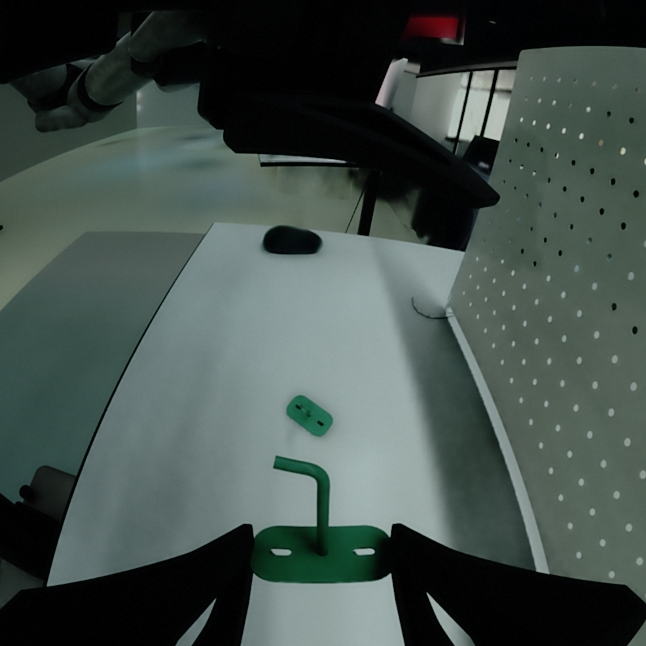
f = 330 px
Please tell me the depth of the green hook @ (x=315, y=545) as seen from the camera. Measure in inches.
3.5 in.

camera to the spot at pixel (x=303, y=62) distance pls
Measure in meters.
0.105 m.

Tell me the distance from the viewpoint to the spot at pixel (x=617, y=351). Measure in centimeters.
16.3 cm.

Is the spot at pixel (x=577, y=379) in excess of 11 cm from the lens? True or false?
True.

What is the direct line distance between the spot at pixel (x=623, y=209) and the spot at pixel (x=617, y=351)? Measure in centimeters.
10.0 cm.

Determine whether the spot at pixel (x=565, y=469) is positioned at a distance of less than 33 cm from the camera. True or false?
True.

